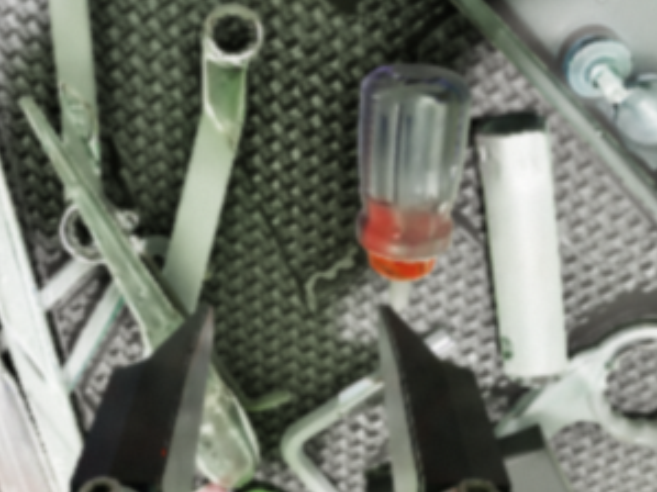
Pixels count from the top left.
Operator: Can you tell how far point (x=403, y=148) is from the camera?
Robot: 19.3 cm
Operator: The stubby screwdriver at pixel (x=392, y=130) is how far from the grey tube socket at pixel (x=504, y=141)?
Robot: 2.8 cm
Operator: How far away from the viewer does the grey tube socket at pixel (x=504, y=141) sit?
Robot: 20.1 cm
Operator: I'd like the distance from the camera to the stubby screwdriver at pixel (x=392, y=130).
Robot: 19.3 cm
